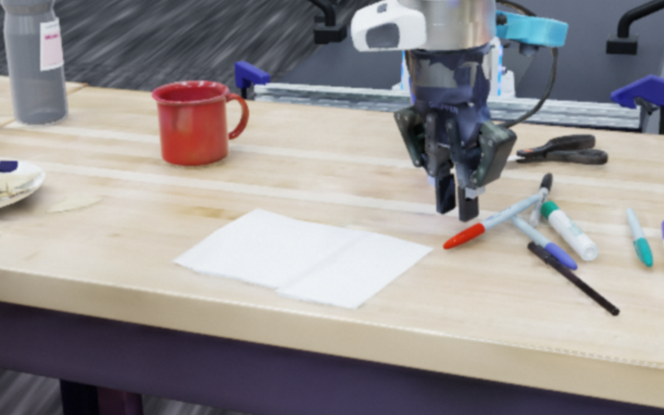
[request] What is the distance between the camera and the white paper at pixel <336, 265>? I need it in feet. No need to be exact.
[reply] 4
[request] What is the distance between the camera and the red mug at pixel <193, 141>? I need it in feet. No need to be exact.
[reply] 5
[request] What is the distance between the camera and the grey water bottle at pixel <25, 33>? I need it in feet. No need to be exact.
[reply] 5
[request] What is the distance between the camera and the loose yellow chip at pixel <59, 206>? I need it in feet. No need to be exact.
[reply] 4
[request] What is the distance between the camera and the spot at pixel <379, 55>? I need it in feet. No need to be exact.
[reply] 7
[request] What is the distance between the camera and the spot at pixel <380, 164>? I need it in feet. No need to be exact.
[reply] 5
